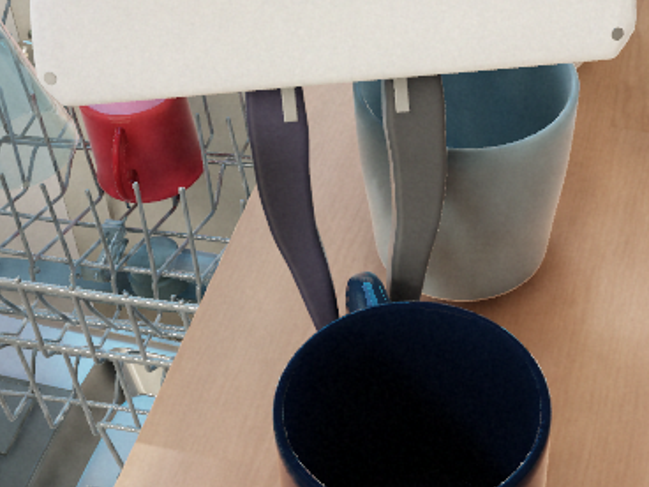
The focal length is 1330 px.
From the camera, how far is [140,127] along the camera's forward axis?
984 mm

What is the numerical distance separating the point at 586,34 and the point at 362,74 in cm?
7.6

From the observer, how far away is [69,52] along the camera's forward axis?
1.440 ft

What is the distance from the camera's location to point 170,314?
1.474 meters

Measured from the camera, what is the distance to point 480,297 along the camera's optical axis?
54.8cm

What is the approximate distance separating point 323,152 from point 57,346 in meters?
0.252

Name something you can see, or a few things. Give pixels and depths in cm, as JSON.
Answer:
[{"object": "dark blue mug", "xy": [418, 484], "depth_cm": 48.0}, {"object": "dishwasher rack", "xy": [177, 277], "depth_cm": 98.3}]

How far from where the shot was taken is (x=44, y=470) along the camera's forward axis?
1.276 m

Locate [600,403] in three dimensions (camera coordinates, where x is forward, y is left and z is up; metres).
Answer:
(0.511, -0.108, -0.062)

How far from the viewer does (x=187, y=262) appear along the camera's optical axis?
98.2cm

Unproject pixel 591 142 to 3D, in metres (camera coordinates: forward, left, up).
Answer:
(0.620, -0.126, 0.048)

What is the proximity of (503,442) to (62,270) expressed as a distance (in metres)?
0.645

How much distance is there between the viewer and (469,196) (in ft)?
1.639

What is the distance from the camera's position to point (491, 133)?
0.578 m

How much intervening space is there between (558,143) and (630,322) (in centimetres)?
8.9
